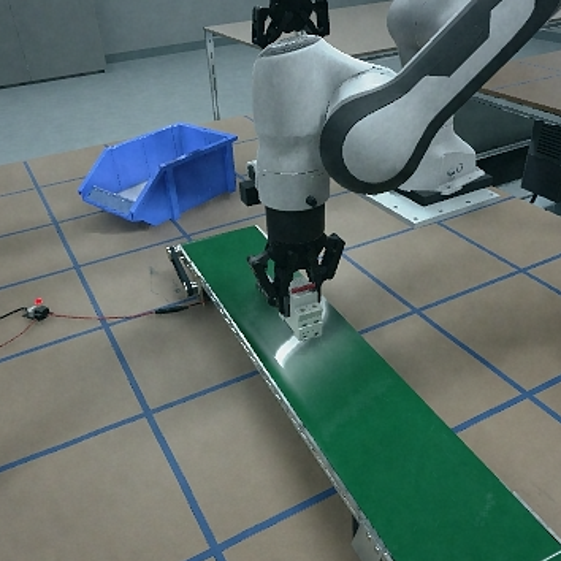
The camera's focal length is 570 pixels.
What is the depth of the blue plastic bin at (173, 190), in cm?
133.0
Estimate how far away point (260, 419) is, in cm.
79.3
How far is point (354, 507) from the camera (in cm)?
59.8
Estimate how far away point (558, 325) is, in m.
0.932
